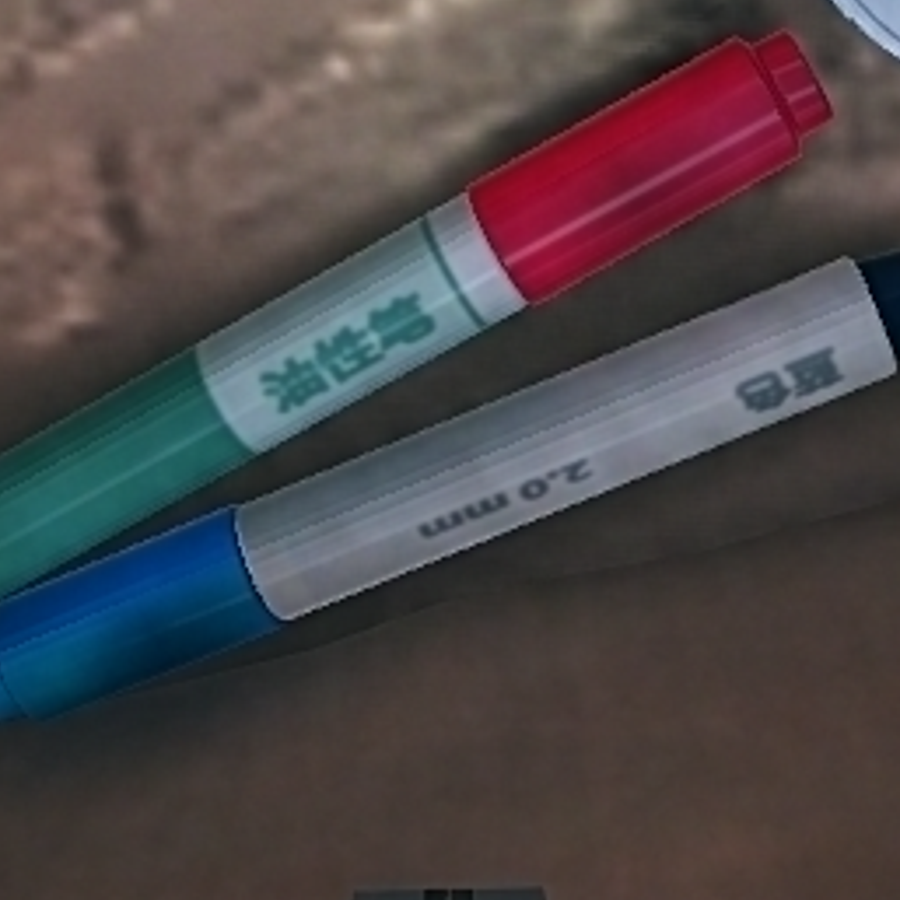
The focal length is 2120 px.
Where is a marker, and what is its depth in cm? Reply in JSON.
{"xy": [730, 376], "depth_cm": 27.4}
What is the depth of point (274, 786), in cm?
26.1
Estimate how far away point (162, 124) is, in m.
0.279
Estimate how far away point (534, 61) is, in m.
0.278
